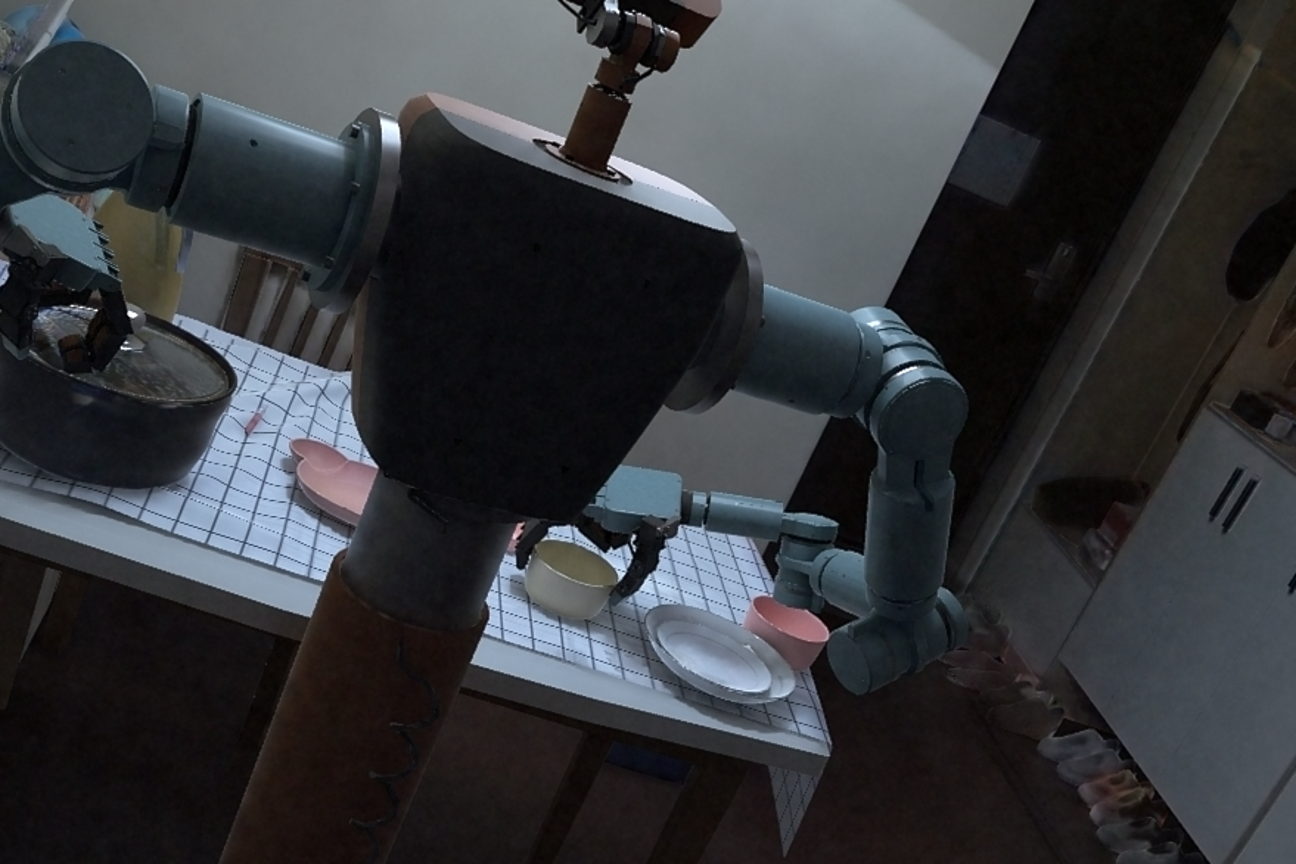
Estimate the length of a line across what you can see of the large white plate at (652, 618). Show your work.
Physical span ≈ 19.7 cm
Opposite edges: (644, 619), (791, 692)
Apparent span = sqrt((791 - 644)^2 + (692 - 619)^2) = 164 px
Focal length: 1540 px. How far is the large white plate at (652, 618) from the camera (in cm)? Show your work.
Depth = focal length * physical span / apparent span = 1540 * 19.7 / 164 = 185.0 cm
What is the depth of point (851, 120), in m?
2.78
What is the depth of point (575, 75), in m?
2.70
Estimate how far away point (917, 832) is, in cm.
334.8
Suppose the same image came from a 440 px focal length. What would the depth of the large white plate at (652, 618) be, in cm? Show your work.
Depth = focal length * physical span / apparent span = 440 * 19.7 / 164 = 52.9 cm
